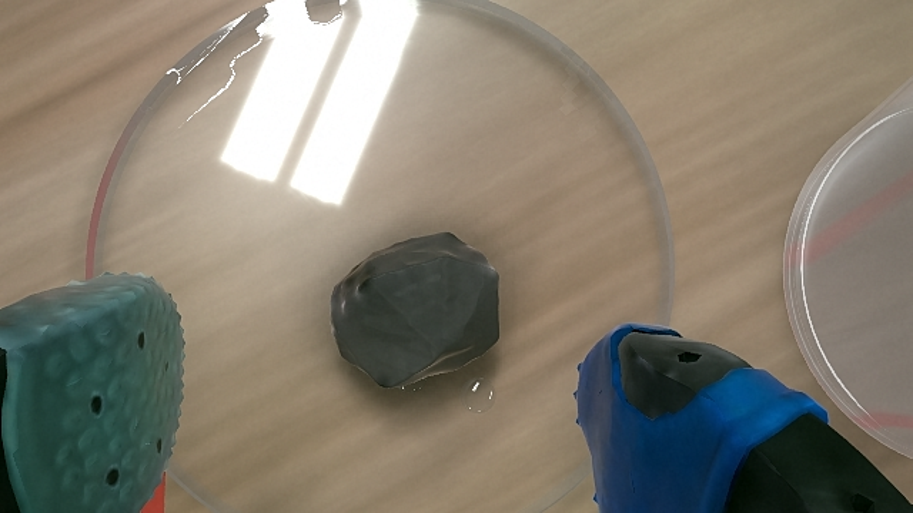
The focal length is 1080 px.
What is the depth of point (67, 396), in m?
0.10
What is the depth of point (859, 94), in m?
0.18
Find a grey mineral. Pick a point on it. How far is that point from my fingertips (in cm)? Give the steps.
Where the fingertips would meet: pixel (393, 337), depth ≈ 11.9 cm
Grey mineral: pixel (440, 321), depth ≈ 15.6 cm
Forward = object depth − fingertip depth = 15.6 − 11.9 = 3.7 cm
Right of the fingertips ≈ 0.5 cm
Down from the fingertips ≈ 0.0 cm
Distance = √(forward² + right² + down²) = √(3.7² + 0.5² + 0.0²) = 3.7 cm
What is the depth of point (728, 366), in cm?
9.5
